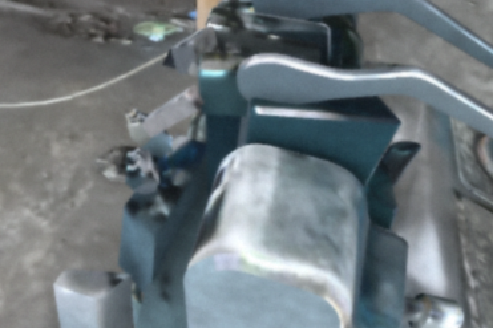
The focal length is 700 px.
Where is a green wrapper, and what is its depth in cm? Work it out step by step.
Pixel: (152, 33)
Edge pixels: (134, 31), (183, 31)
Apparent size = 183 - 134 = 49 px
Actual size: about 14.7 cm
Distance from the camera = focal length * actual size / apparent size = 700 * 14.7 / 49 = 210.0 cm
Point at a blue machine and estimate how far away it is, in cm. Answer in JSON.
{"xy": [294, 217], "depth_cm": 29.3}
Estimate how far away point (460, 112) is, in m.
0.307
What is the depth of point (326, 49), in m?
0.354
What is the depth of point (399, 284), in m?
0.332
